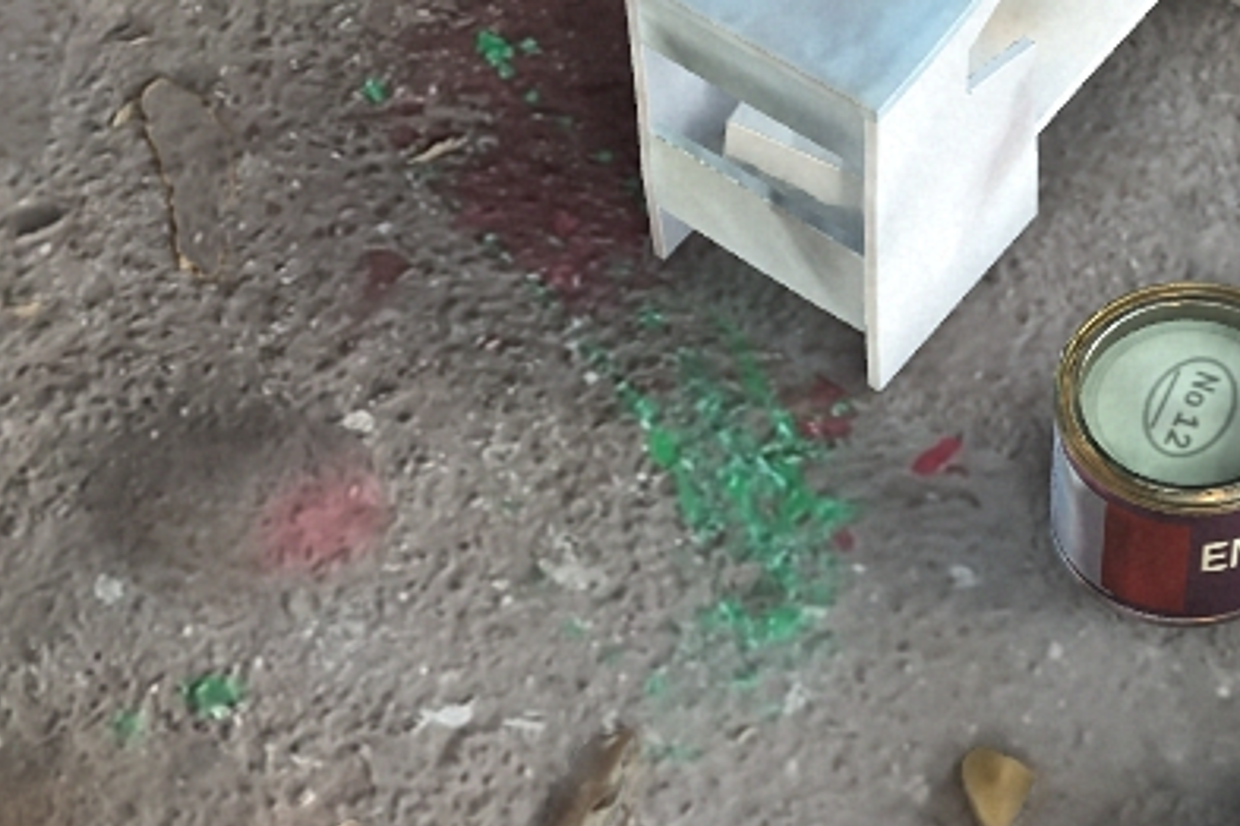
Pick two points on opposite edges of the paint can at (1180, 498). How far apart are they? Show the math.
Physical size ≈ 10.2 cm
Endpoints: (1180, 281), (1180, 627)
Apparent size = 627 − 281 = 346 px
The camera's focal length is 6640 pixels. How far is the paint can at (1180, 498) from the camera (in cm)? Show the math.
Distance from the camera = focal length × physical size ÷ apparent size = 6640 × 10.2 ÷ 346 = 195.7 cm
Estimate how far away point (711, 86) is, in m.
2.01
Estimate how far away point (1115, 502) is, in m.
1.93
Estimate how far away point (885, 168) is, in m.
1.91
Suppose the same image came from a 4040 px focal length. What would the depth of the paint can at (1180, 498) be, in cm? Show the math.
Distance from the camera = focal length × physical size ÷ apparent size = 4040 × 10.2 ÷ 346 = 119.1 cm
